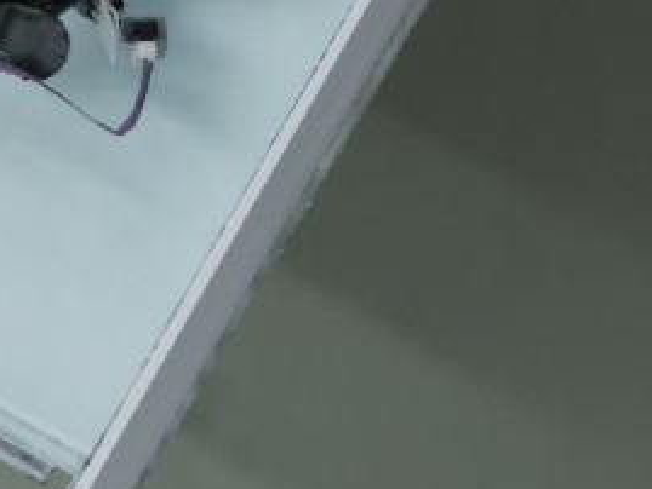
Input: Report the depth value at the surface at [158, 453]. I need it in feet.
Output: 5.1
Input: The surface at [61, 6] from the surface at [35, 59], distance in feet?
Output: 0.3
Input: Not the pixel distance, the real one: how far is the surface at [158, 453] from the surface at [54, 25] in feet?
Output: 1.4
Input: What's the depth to the surface at [54, 25] in feet?
Output: 4.4
Input: Range to the surface at [35, 59] in feet?
Output: 4.4
Input: Could you estimate how far the surface at [61, 6] is from the camera in feet?
Output: 4.6
